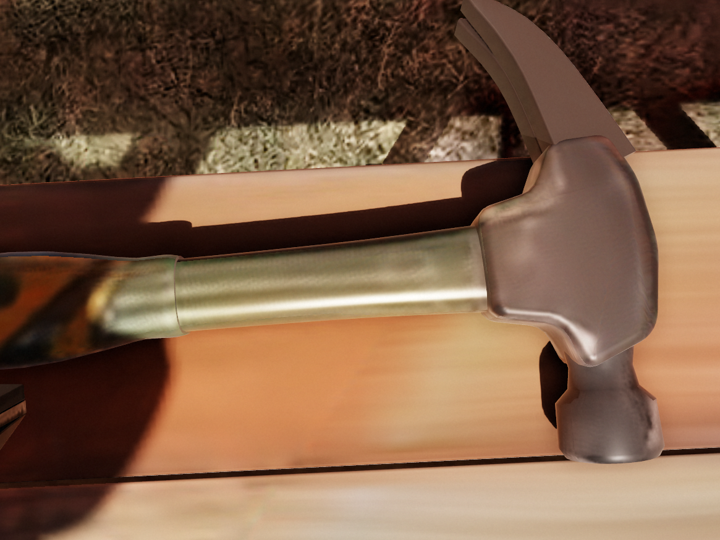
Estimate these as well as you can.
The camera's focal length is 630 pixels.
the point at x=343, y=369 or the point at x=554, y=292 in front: The point at x=554, y=292
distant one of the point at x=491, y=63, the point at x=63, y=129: The point at x=63, y=129
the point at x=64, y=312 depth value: 18 cm
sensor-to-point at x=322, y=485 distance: 20 cm
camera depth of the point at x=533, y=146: 20 cm
